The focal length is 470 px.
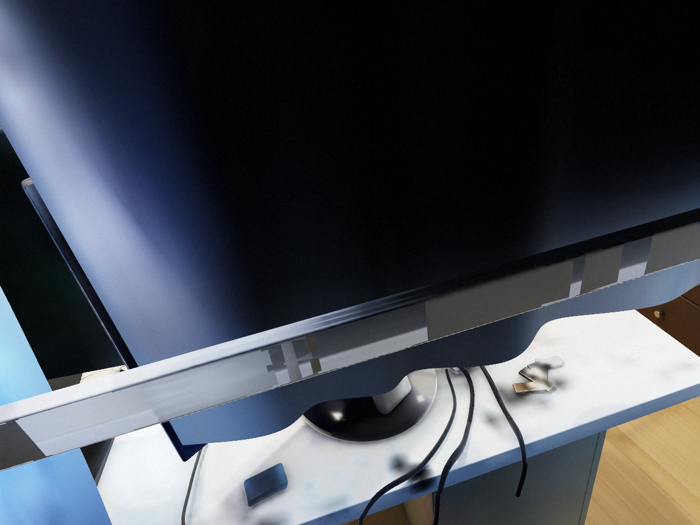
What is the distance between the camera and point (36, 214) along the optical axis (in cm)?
46.5

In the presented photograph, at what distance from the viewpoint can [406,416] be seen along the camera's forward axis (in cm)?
63.7

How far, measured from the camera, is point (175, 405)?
0.385 metres

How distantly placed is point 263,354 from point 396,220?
171mm

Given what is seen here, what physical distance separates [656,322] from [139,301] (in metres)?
1.737

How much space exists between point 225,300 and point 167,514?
353mm

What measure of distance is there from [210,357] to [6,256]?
27.6cm

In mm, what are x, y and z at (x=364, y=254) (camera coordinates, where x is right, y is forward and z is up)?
(13, 423, 8)

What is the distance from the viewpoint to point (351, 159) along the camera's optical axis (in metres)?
0.377

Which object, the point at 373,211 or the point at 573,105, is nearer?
the point at 373,211

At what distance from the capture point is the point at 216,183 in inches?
13.87

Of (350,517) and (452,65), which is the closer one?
(452,65)

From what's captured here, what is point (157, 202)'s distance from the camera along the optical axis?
346mm

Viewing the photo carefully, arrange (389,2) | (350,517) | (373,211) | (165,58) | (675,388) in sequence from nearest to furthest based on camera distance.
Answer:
(165,58) < (389,2) < (373,211) < (350,517) < (675,388)

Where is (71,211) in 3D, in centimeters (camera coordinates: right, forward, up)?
(-20.9, 34.9, 3.8)

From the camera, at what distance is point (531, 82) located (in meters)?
0.379

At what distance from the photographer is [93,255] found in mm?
370

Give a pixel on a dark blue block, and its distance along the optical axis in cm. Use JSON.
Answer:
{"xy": [279, 481], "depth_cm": 58.2}
